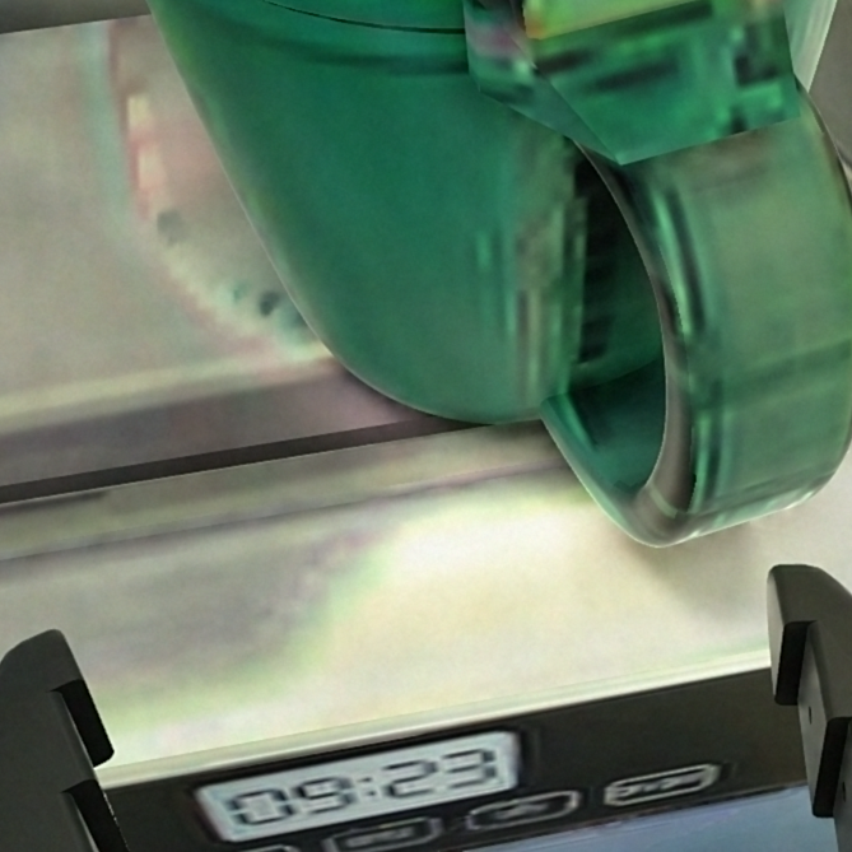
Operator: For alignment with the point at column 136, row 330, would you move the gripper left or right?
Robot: Left
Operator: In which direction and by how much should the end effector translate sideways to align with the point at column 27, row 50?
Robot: Left by 0.112 meters
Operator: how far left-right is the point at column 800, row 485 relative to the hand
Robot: Right by 0.029 meters
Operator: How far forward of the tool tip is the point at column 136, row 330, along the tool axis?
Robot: 0.109 meters
